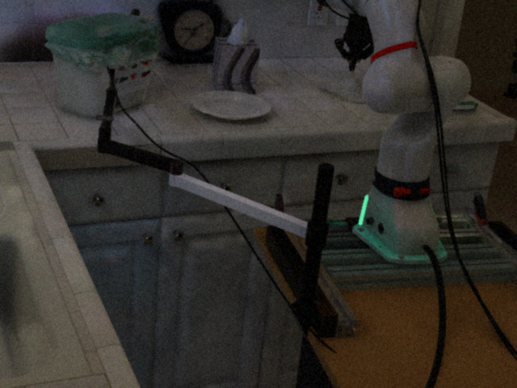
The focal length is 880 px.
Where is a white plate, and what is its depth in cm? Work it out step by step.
Pixel: (218, 100)
Opposite edges: (192, 105), (269, 105)
Apparent size = 269 - 192 = 77 px
Physical size ≈ 20.9 cm
Distance = focal length × physical size / apparent size = 880 × 20.9 / 77 = 238.9 cm
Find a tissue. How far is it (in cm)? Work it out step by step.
Pixel: (238, 35)
Opposite edges: (231, 29), (249, 37)
Apparent size = √((249 - 231)² + (37 - 29)²) = 20 px
Physical size ≈ 5.5 cm
Distance = focal length × physical size / apparent size = 880 × 5.5 / 20 = 242.0 cm
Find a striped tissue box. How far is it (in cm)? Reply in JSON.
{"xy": [233, 77], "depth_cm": 243.5}
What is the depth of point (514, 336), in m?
1.668
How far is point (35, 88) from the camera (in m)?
2.332
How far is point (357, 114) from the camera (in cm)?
240.3
